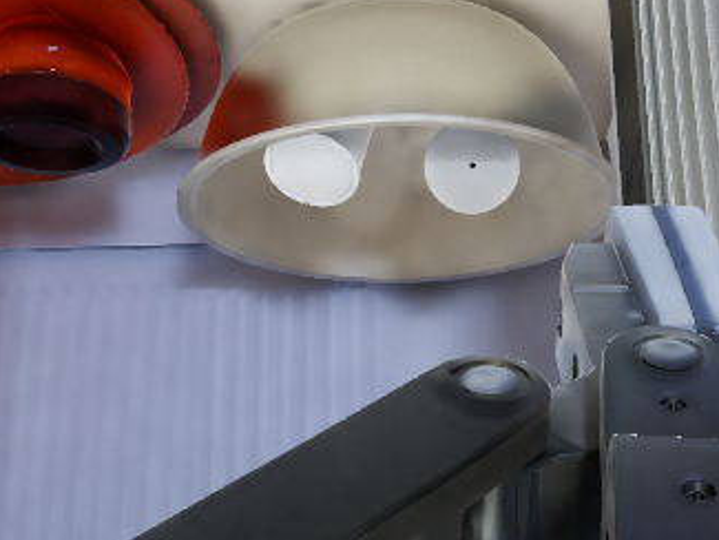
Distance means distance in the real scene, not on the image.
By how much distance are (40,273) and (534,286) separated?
0.799 ft

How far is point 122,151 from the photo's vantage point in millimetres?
532

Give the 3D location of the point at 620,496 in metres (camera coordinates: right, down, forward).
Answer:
(0.019, 0.016, 0.094)

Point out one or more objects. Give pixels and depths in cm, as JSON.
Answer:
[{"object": "red round container", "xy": [27, 45], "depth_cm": 50.5}]

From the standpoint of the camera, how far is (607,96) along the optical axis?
60.4 cm

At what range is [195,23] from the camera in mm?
511

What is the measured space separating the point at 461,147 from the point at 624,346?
368 mm

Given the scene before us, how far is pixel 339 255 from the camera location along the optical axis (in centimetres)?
61.8

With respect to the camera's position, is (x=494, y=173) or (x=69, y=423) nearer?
(x=494, y=173)

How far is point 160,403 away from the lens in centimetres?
62.6

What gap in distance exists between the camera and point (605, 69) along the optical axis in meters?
0.58

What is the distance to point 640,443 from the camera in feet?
0.33

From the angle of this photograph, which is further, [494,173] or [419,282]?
[419,282]

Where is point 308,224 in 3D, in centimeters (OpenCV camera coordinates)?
(-2.4, -2.1, 61.4)

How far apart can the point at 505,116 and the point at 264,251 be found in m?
0.17

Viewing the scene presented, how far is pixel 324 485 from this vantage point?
10.4cm

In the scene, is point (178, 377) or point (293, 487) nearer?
point (293, 487)

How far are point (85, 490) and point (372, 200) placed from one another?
0.19m
